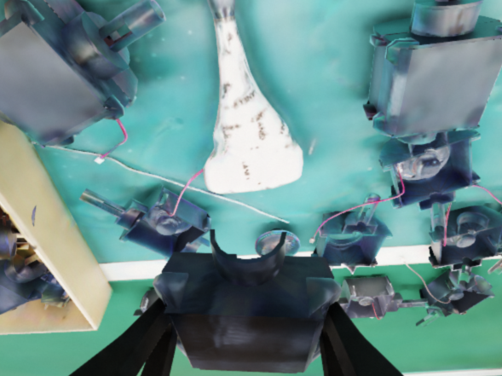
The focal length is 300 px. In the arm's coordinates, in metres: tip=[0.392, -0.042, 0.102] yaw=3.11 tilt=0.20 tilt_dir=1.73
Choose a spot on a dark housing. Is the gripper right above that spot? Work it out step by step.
Dark housing: at (14, 73)
Where the gripper would land: (250, 146)
Offset right in the picture: about -0.119 m
Offset up in the picture: about 0.065 m
Picture right, in the arm's axes = (cos(yaw), sin(yaw)) = (cos(3.11), sin(3.11)) = (-1.000, 0.032)
Picture up, in the arm's axes = (-sin(yaw), cos(yaw)) = (-0.032, -1.000)
Move = offset right * picture right + offset up * picture up = -0.119 * (-1.000, 0.032) + 0.065 * (-0.032, -1.000) = (0.117, -0.069) m
New position = tip + move = (0.392, -0.042) + (0.117, -0.069) = (0.509, -0.111) m
Distance to move = sqrt(0.117^2 + (-0.069)^2) = 0.136 m
Lined up (within 0.02 m)? 0.136 >= 0.02, so no
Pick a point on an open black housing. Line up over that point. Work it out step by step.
Open black housing: at (428, 185)
Where the gripper would land: (250, 146)
Offset right in the picture: about 0.157 m
Offset up in the picture: about -0.055 m
Picture right, in the arm's axes = (cos(yaw), sin(yaw)) = (cos(3.11), sin(3.11)) = (-1.000, 0.032)
Picture up, in the arm's axes = (-sin(yaw), cos(yaw)) = (-0.032, -1.000)
Move = offset right * picture right + offset up * picture up = 0.157 * (-1.000, 0.032) + (-0.055) * (-0.032, -1.000) = (-0.155, 0.060) m
New position = tip + move = (0.392, -0.042) + (-0.155, 0.060) = (0.237, 0.018) m
Distance to move = sqrt((-0.155)^2 + 0.060^2) = 0.166 m
Lined up already (within 0.02 m)? 0.166 >= 0.02, so no
